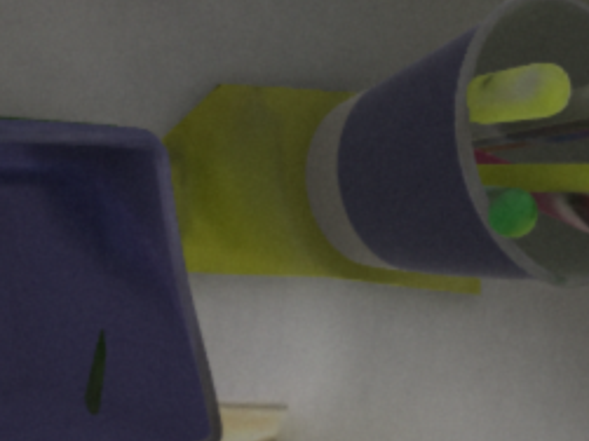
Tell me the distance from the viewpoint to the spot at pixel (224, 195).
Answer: 352mm
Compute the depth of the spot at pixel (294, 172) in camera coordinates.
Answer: 368mm
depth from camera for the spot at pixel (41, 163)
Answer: 281mm
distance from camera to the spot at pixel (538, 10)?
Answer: 311mm
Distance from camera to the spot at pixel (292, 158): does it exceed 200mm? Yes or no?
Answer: yes
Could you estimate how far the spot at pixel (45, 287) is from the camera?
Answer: 302mm
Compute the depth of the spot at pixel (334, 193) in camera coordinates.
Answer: 349mm
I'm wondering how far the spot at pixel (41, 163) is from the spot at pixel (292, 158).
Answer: 109mm
